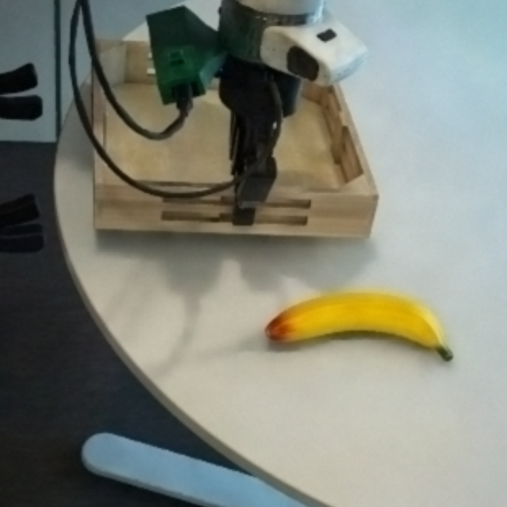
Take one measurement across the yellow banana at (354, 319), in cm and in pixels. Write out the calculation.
True size ≈ 15.8 cm
Edge pixels: (282, 311), (441, 330)
Size in the image = √((441 - 282)² + (330 - 311)²) = 160 px
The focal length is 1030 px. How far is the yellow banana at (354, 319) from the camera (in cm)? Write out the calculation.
Distance = focal length × true size / size in the image = 1030 × 15.8 / 160 = 101.7 cm
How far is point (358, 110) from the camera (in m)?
1.268
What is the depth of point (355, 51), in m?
0.875
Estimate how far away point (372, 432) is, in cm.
94.3
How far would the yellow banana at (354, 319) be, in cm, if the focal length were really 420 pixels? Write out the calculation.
Distance = focal length × true size / size in the image = 420 × 15.8 / 160 = 41.5 cm
